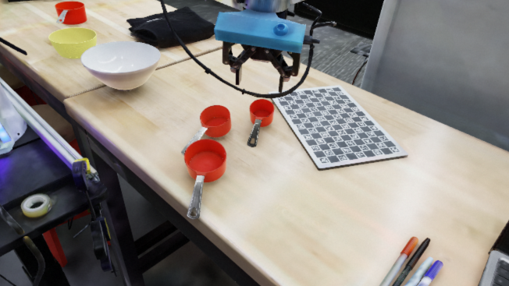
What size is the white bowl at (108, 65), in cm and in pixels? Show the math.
True span ≈ 16.4 cm
Edge pixels: (83, 66), (157, 66)
Apparent span = 157 − 83 = 74 px
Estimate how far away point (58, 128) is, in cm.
125.0
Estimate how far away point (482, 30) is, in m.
0.815
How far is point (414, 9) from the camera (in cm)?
89.2
